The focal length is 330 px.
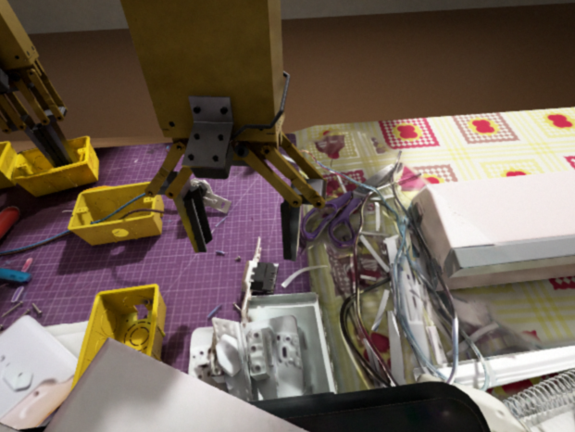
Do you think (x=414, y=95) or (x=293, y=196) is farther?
(x=414, y=95)

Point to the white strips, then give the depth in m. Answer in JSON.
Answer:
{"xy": [406, 296], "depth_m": 0.366}

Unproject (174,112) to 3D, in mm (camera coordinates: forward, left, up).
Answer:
(219, 75, 69)

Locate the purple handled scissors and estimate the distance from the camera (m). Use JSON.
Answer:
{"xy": [346, 196], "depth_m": 0.453}

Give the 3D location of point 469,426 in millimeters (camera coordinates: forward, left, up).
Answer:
(169, -93, -107)

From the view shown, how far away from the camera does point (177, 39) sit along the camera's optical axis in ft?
0.616

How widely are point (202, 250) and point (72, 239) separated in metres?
0.240

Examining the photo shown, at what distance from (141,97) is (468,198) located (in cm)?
218.2

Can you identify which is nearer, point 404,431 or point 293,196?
point 404,431

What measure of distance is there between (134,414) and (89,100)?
2.413m

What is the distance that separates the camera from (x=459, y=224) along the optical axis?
1.135ft

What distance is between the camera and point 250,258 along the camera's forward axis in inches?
16.26

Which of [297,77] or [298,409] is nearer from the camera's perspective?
[298,409]

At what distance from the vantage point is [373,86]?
2009 mm

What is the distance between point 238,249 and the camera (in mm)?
422

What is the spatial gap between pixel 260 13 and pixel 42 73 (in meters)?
0.398

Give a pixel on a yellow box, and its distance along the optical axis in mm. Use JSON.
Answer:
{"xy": [29, 171], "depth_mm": 494}

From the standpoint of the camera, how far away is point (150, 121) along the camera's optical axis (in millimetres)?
1914

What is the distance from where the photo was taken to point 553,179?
38.0 cm

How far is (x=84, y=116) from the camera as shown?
1991mm
